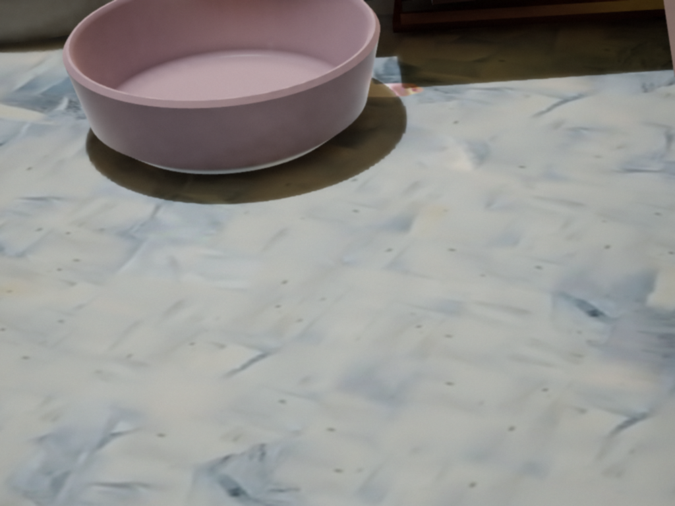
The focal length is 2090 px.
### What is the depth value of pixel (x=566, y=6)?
Approximately 80cm.

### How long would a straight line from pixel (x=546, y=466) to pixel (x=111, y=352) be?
My estimate is 14cm.

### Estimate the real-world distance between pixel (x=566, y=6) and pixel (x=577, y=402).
Best guess: 25cm.

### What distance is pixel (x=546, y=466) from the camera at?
Somewhere near 56cm.

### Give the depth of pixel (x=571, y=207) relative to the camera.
Pixel (x=571, y=207) sits about 68cm away.

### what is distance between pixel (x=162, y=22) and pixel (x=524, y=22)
Around 14cm, point to point.

